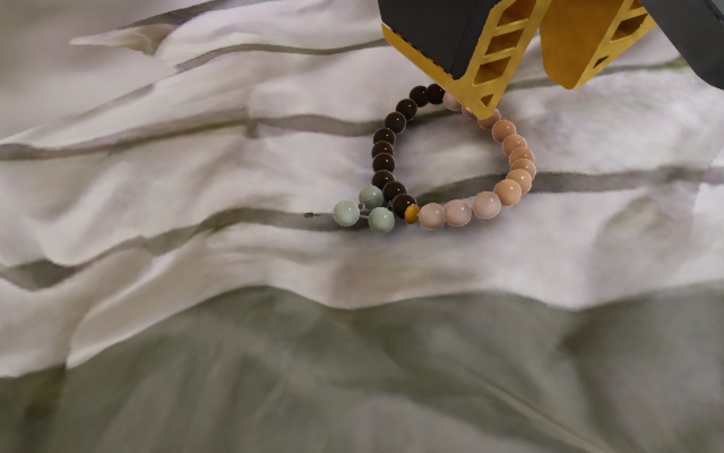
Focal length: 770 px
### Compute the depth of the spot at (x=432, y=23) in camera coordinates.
roughly 20.5cm

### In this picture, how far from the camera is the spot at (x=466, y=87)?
roughly 21.7cm

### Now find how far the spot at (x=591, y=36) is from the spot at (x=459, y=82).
roughly 5.2cm

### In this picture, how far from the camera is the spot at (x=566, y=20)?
roughly 24.3cm

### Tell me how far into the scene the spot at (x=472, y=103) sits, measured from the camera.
roughly 22.7cm

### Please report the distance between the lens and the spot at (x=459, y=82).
roughly 21.3cm

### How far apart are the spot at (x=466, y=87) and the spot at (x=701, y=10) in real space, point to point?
roughly 8.3cm

